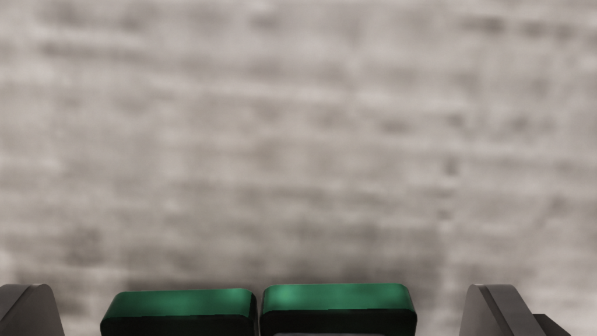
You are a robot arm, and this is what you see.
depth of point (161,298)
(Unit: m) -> 0.090
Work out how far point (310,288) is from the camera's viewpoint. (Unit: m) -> 0.090
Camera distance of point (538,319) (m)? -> 0.083
